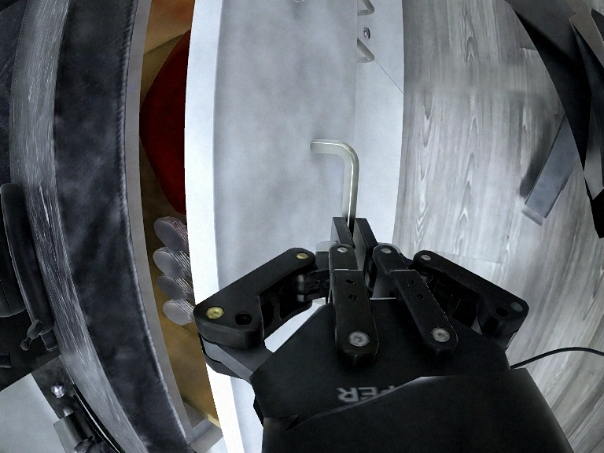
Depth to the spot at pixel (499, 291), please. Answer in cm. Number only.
9.6
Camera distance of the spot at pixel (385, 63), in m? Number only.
0.501
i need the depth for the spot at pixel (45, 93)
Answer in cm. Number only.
8.8
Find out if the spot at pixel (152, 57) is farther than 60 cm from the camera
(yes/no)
No
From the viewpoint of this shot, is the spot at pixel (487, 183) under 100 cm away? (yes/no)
Yes
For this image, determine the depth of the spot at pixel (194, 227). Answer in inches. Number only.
4.7
